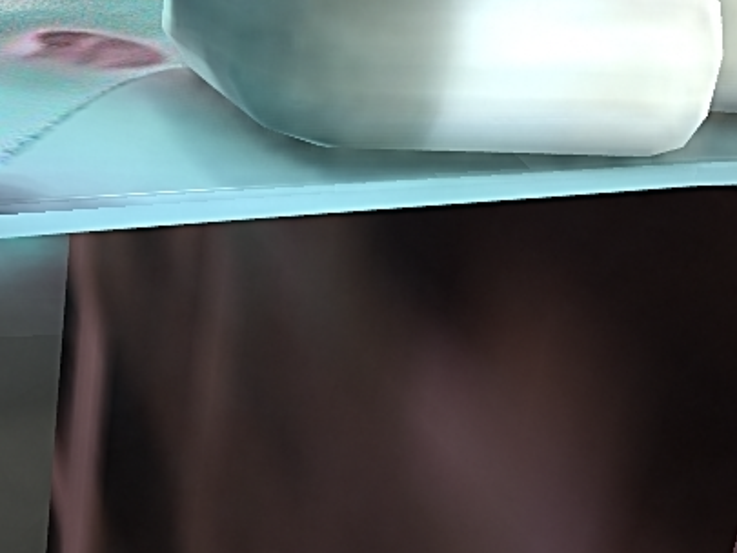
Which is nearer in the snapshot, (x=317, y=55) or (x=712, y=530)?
(x=317, y=55)

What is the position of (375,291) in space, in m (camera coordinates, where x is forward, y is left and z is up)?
(0.793, -0.004, -0.009)

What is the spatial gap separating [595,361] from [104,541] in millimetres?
970

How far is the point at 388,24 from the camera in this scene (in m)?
0.296

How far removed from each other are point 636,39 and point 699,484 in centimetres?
24.4

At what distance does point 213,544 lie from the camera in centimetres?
108.5

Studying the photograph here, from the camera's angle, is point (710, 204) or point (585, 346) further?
point (585, 346)

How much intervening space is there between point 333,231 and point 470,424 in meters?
0.210

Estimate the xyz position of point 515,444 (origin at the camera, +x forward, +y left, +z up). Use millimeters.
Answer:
(644, -72, -83)

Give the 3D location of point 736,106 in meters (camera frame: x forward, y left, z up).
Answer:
(0.414, -0.116, 0.054)

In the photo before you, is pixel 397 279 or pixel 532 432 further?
pixel 397 279

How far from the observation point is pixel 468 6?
1.000 feet

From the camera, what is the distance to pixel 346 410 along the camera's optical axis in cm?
83.4

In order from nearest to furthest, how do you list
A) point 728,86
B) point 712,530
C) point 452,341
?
point 728,86
point 712,530
point 452,341

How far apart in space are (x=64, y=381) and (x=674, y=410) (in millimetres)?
1194

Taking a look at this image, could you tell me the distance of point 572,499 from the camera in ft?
1.963

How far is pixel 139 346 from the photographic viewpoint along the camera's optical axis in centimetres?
129.4

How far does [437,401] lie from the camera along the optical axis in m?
0.720

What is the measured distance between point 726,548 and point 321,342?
41.3cm

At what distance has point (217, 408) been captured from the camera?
107.3cm

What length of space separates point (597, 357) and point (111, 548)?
37.05 inches

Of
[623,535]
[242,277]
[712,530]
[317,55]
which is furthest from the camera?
[242,277]

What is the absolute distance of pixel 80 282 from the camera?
1.526 m
